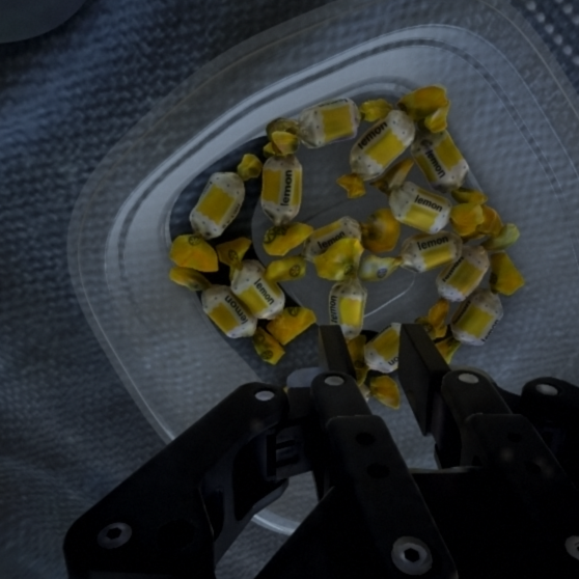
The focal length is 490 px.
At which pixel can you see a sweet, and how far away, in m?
(353, 310), 0.200 m

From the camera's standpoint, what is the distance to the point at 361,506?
0.078 metres

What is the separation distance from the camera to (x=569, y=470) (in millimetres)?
124

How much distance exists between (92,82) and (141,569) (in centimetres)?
17.2

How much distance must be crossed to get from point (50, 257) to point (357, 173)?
0.436ft

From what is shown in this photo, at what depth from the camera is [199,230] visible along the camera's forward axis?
19.6 centimetres

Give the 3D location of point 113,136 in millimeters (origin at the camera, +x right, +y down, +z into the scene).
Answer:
(-69, -60, 193)

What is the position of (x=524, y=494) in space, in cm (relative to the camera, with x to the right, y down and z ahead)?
(3.9, 3.4, 8.0)

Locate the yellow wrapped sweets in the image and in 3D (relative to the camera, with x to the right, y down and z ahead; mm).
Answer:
(342, 110), at (20, -65, 177)

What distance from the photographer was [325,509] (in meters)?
0.086

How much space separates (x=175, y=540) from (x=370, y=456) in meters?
0.036

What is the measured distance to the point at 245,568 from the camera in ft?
0.842

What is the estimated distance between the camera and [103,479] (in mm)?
232

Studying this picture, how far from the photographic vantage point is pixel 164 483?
8.9 centimetres

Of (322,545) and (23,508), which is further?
(23,508)

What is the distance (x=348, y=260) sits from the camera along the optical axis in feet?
0.637

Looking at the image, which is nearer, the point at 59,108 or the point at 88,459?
the point at 59,108

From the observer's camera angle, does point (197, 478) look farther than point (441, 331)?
No

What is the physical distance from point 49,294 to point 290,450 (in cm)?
14.5
